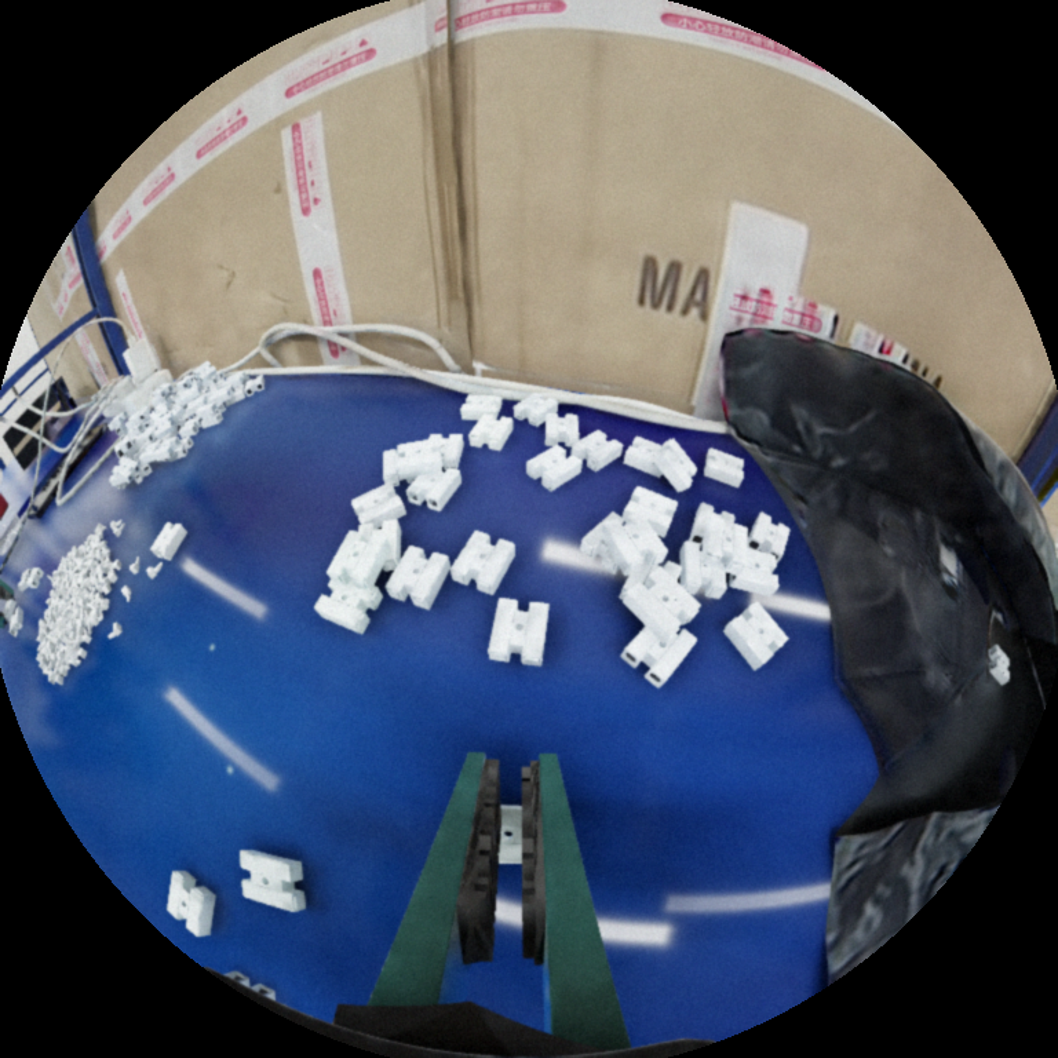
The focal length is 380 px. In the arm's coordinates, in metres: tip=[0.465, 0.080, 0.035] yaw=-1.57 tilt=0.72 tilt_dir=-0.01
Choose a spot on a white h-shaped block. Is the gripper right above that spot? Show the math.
White h-shaped block: at (507, 627)
Where the gripper would land: (515, 792)
Offset right in the image ≈ -0.003 m
Offset up in the image ≈ 0.053 m
Image right, in the arm's axes = (cos(yaw), sin(yaw)) = (cos(-1.57), sin(-1.57)) = (0.001, -1.000)
Image up, in the arm's axes = (-sin(yaw), cos(yaw)) = (1.000, 0.001)
Move = offset right × image right + offset up × image up = -0.003 × (0.001, -1.000) + 0.053 × (1.000, 0.001) = (0.053, 0.003) m
Target = tip + move = (0.465, 0.080) + (0.053, 0.003) = (0.518, 0.083) m
Distance to move = √(0.053² + 0.003²) = 0.053 m
Lined up (within 0.02 m)? 0.053 ≥ 0.02, so no
